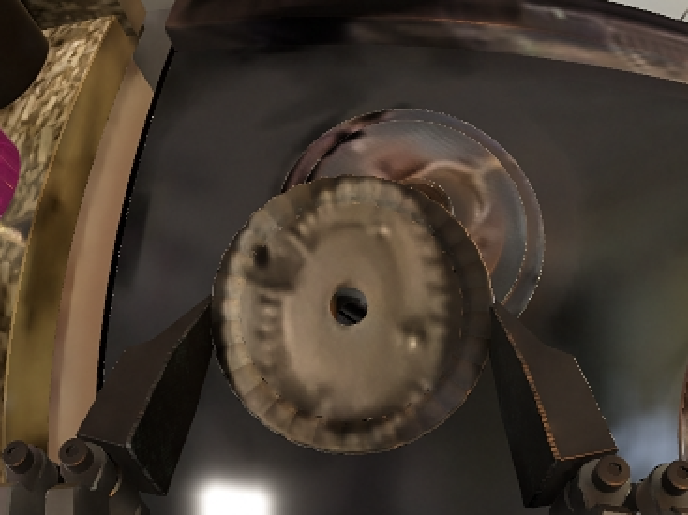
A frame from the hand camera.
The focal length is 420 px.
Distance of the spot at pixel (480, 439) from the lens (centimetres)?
18.2 cm.
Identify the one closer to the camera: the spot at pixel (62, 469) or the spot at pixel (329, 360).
The spot at pixel (62, 469).
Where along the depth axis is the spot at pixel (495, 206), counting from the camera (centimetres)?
20.0 cm.
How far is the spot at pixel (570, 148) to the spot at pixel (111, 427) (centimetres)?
25.4 cm.
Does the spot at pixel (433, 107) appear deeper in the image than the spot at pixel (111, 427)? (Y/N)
Y.
